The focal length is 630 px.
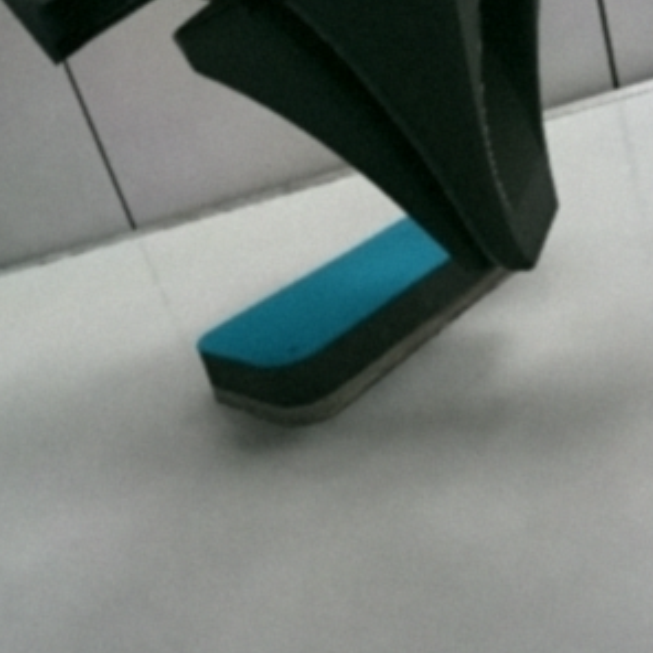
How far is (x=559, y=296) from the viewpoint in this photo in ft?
0.549

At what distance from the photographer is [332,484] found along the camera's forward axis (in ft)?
0.413

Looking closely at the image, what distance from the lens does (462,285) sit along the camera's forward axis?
17.7cm

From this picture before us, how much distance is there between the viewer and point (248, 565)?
4.45 inches

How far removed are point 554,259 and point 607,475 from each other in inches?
4.00

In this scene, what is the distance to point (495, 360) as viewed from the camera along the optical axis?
0.148m

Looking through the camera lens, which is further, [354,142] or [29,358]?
[29,358]

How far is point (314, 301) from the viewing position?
0.175 m

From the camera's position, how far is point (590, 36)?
16.26 inches

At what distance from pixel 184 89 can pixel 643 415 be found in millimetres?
465

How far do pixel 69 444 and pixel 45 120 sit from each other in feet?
1.449

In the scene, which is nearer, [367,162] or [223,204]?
[367,162]

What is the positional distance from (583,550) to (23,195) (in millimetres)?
592

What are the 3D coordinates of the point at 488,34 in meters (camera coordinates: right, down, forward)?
(0.029, -0.052, 0.107)

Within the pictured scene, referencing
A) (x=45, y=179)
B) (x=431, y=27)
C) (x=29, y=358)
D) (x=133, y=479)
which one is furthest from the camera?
(x=45, y=179)

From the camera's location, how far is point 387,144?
0.339ft

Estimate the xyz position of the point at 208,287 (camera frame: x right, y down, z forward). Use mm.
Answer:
(-56, -19, 298)
